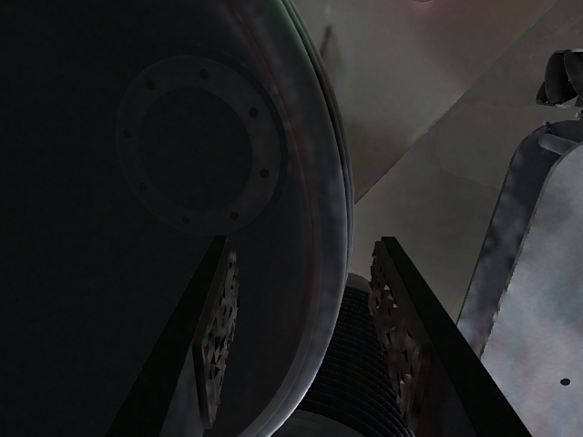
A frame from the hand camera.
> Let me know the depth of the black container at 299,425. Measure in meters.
Close to 0.405 m.
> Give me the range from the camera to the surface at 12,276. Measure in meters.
It's roughly 0.273 m from the lens.
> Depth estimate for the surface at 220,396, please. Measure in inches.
About 7.8 in.
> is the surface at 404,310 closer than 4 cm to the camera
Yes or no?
No.
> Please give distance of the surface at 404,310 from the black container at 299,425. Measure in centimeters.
Around 37.9 cm.
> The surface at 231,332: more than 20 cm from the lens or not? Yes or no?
No.
